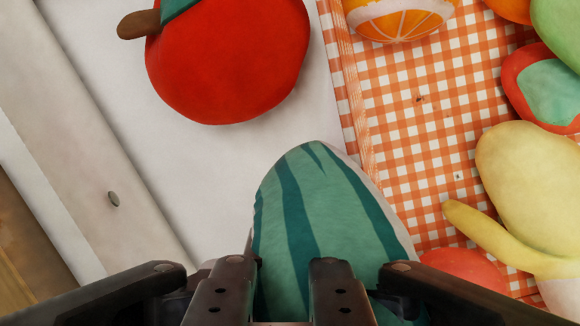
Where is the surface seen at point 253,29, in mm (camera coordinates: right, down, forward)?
(-15, -56, 202)

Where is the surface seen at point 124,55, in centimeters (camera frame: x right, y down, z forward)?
(-9.3, -6.1, 27.1)

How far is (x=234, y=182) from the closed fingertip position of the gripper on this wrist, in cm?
11.4

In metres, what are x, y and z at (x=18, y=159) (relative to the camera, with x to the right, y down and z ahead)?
(-0.105, -0.001, 0.186)

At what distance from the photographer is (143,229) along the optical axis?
250mm

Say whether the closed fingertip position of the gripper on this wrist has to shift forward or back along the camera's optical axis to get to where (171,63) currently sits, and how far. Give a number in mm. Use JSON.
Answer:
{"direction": "forward", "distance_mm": 29}

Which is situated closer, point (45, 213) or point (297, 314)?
point (297, 314)

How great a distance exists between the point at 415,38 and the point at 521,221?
110 millimetres

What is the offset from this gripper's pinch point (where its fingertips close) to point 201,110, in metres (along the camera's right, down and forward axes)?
(-0.039, -0.058, 0.044)

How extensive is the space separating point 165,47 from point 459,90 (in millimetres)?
166

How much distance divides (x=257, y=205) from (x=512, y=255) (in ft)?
0.494

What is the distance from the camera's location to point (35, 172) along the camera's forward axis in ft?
0.615

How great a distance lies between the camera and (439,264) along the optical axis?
0.246m

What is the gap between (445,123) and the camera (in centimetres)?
27.9

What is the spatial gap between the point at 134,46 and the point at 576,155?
242 millimetres

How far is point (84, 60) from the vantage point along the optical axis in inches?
10.67

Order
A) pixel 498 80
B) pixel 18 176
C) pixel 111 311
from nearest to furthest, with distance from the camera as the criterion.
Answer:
pixel 111 311
pixel 18 176
pixel 498 80

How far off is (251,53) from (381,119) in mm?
102

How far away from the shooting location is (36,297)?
168 mm

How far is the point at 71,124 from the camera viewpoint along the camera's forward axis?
0.764ft

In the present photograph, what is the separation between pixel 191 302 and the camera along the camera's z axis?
0.320ft

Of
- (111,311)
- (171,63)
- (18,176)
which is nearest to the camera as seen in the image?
(111,311)

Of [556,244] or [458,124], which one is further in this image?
[458,124]

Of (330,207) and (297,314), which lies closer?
(297,314)

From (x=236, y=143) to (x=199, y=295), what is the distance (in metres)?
0.187

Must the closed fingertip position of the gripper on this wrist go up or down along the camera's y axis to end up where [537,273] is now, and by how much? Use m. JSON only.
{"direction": "down", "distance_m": 0.023}

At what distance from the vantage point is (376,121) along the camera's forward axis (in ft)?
0.910
